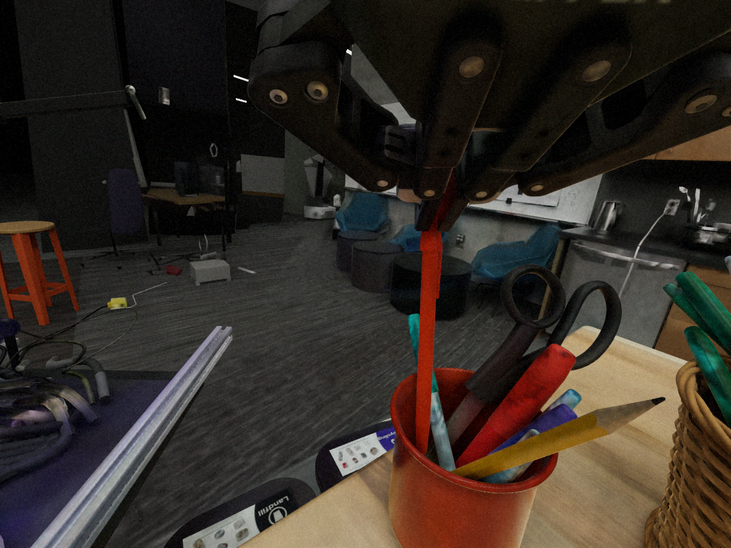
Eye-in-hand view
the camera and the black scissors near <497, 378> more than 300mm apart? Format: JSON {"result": false}
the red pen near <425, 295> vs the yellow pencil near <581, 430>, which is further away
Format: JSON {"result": "red pen"}
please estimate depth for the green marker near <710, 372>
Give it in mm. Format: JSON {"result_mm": 170}
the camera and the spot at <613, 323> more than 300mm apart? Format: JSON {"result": false}
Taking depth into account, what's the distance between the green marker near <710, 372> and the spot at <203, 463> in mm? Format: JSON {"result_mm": 1612}
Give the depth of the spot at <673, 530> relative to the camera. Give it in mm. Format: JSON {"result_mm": 178}
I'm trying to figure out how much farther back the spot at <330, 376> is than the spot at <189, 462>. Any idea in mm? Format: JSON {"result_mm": 592}
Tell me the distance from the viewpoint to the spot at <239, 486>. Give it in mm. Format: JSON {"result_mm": 1245}
